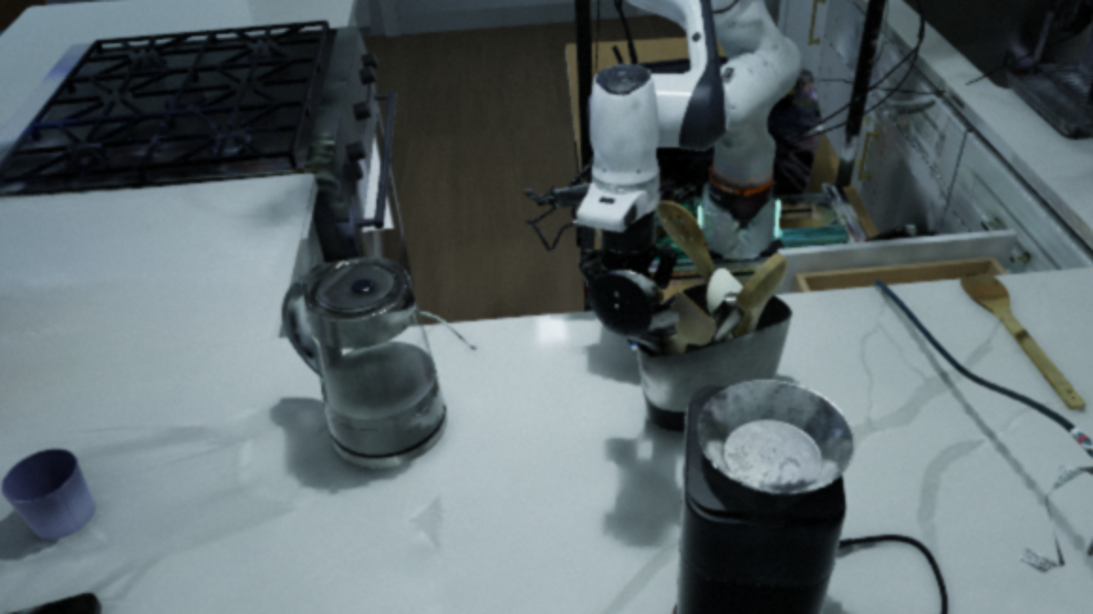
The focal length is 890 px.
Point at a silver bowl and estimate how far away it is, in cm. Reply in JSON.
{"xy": [802, 444], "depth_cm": 81.4}
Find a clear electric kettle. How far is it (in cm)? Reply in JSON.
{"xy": [362, 352], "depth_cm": 103.8}
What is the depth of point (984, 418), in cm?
117.3
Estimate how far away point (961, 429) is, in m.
1.159
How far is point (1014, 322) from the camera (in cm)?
130.7
